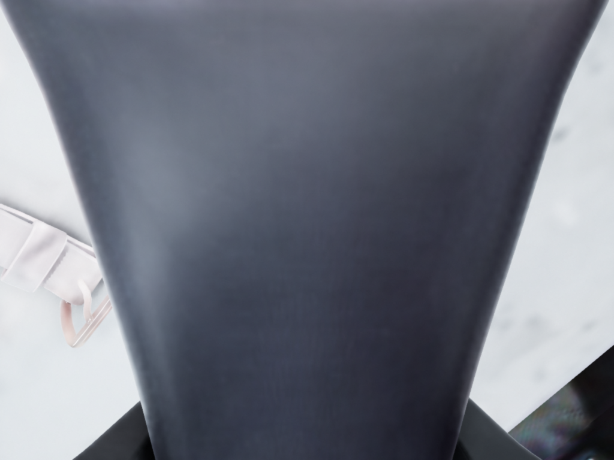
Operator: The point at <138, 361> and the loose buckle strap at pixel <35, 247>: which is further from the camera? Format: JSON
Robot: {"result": "loose buckle strap at pixel <35, 247>"}
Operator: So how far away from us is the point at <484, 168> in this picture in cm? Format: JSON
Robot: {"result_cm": 5.9}
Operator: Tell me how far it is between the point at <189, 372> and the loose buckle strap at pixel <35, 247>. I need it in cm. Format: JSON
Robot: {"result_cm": 14.8}
